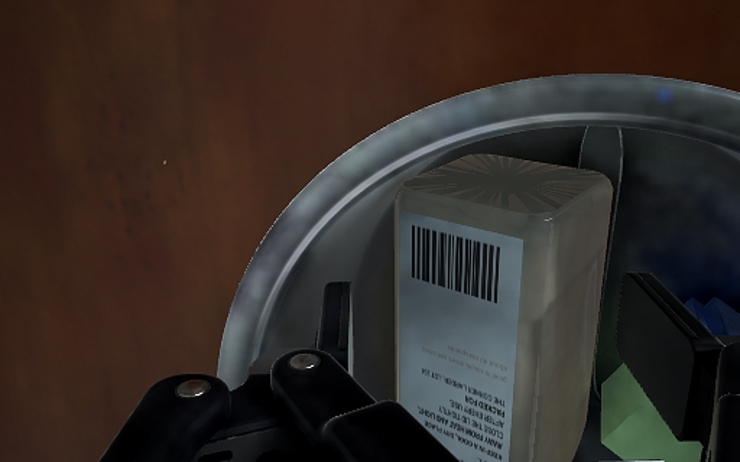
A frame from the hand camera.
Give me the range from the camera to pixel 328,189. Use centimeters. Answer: 13.1 centimeters
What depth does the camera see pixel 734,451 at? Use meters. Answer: 0.088 meters
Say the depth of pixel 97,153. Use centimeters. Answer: 24.4 centimeters
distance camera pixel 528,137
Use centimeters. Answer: 19.1 centimeters
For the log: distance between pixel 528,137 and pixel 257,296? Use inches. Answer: 3.7 inches
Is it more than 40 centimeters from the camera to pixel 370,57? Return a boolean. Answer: False
